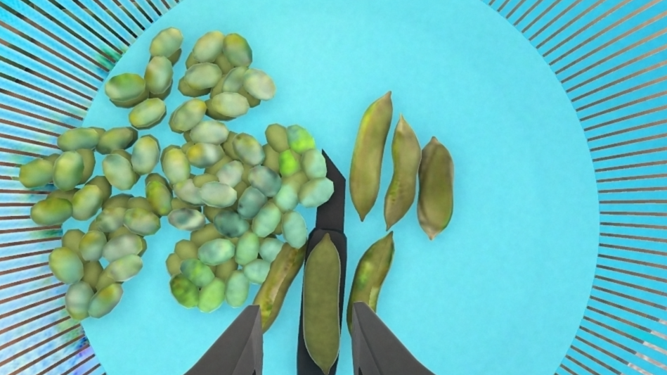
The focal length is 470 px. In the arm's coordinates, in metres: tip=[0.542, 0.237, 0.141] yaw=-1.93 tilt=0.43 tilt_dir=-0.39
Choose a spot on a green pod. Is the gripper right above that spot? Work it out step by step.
Green pod: pixel (367, 191)
Going straight down, the gripper lands at: (305, 276)
Error right in the picture ~ 0.024 m
Error up in the picture ~ 0.030 m
Picture right, in the arm's axes = (cos(yaw), sin(yaw)) = (cos(-1.93), sin(-1.93)) = (-0.352, -0.936)
Picture up, in the arm's axes = (-sin(yaw), cos(yaw)) = (0.936, -0.352)
Move = error right * picture right + error up * picture up = 0.024 * (-0.352, -0.936) + 0.030 * (0.936, -0.352) = (0.020, -0.033) m
New position = tip + move = (0.542, 0.237) + (0.020, -0.033) = (0.562, 0.204) m
Length of the move = sqrt(0.020**2 + (-0.033)**2) = 0.039 m
Lined up (within 0.02 m)? 0.039 >= 0.02, so no
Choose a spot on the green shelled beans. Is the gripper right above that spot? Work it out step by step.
Green shelled beans: pixel (232, 81)
Going straight down, the gripper lands at: (305, 276)
Error right in the picture ~ -0.025 m
Error up in the picture ~ 0.072 m
Picture right, in the arm's axes = (cos(yaw), sin(yaw)) = (cos(-1.93), sin(-1.93)) = (-0.352, -0.936)
Picture up, in the arm's axes = (-sin(yaw), cos(yaw)) = (0.936, -0.352)
Move = error right * picture right + error up * picture up = -0.025 * (-0.352, -0.936) + 0.072 * (0.936, -0.352) = (0.076, -0.002) m
New position = tip + move = (0.542, 0.237) + (0.076, -0.002) = (0.618, 0.235) m
Length of the move = sqrt(0.076**2 + (-0.002)**2) = 0.076 m
Lined up (within 0.02 m)? 0.076 >= 0.02, so no
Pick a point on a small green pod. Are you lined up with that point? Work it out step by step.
Small green pod: pixel (434, 178)
Going straight down, the gripper lands at: (305, 276)
Error right in the picture ~ 0.049 m
Error up in the picture ~ 0.034 m
Picture right, in the arm's axes = (cos(yaw), sin(yaw)) = (cos(-1.93), sin(-1.93)) = (-0.352, -0.936)
Picture up, in the arm's axes = (-sin(yaw), cos(yaw)) = (0.936, -0.352)
Move = error right * picture right + error up * picture up = 0.049 * (-0.352, -0.936) + 0.034 * (0.936, -0.352) = (0.015, -0.058) m
New position = tip + move = (0.542, 0.237) + (0.015, -0.058) = (0.557, 0.179) m
Length of the move = sqrt(0.015**2 + (-0.058)**2) = 0.060 m
Lined up (within 0.02 m)? 0.060 >= 0.02, so no
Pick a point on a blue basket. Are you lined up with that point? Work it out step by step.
Blue basket: pixel (332, 64)
Going straight down, the gripper lands at: (305, 276)
Error right in the picture ~ 0.012 m
Error up in the picture ~ 0.081 m
Picture right, in the arm's axes = (cos(yaw), sin(yaw)) = (cos(-1.93), sin(-1.93)) = (-0.352, -0.936)
Picture up, in the arm's axes = (-sin(yaw), cos(yaw)) = (0.936, -0.352)
Move = error right * picture right + error up * picture up = 0.012 * (-0.352, -0.936) + 0.081 * (0.936, -0.352) = (0.072, -0.040) m
New position = tip + move = (0.542, 0.237) + (0.072, -0.040) = (0.614, 0.197) m
Length of the move = sqrt(0.072**2 + (-0.040)**2) = 0.082 m
Lined up (within 0.02 m)? 0.082 >= 0.02, so no
